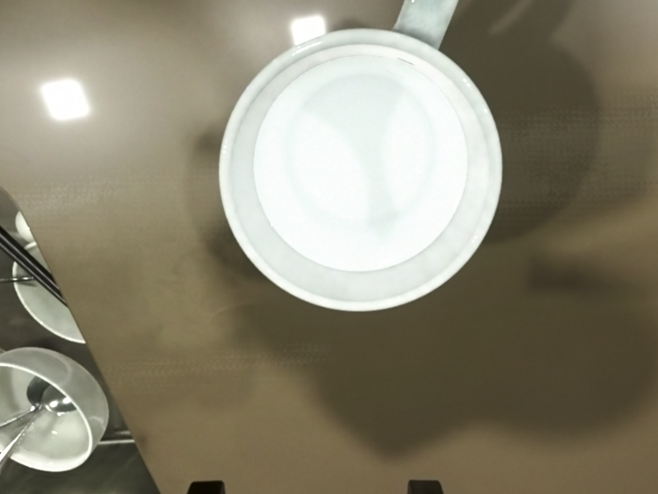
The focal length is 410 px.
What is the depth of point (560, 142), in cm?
18.5
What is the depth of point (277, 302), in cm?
23.4
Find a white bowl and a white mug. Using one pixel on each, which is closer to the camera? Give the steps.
White bowl: pixel (31, 382), depth ≈ 47.3 cm
White mug: pixel (380, 211), depth ≈ 15.8 cm
Comparison: 15.8 < 47.3
Closer to the camera: white mug
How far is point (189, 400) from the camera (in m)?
0.27
